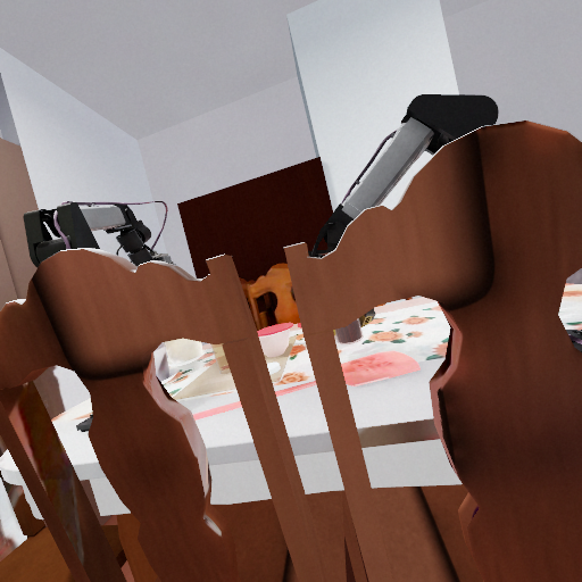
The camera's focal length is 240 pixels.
The distance separating the dining chair at <99, 324> and the tan placemat at <208, 381> is roughly 41.0 centimeters.
The depth of the tan placemat at <208, 381> is 66.7 centimeters.
Out of the surface at <346, 375> and the surface at <301, 281>, the one further from the camera is the surface at <346, 375>.
The dining chair at <99, 324> has a depth from the camera of 31.2 centimeters.
